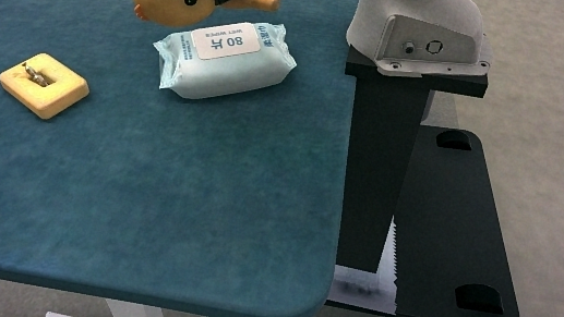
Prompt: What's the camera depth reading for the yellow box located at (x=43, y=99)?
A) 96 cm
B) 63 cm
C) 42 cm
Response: B

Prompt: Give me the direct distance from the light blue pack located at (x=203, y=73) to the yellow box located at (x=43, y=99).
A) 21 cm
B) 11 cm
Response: A

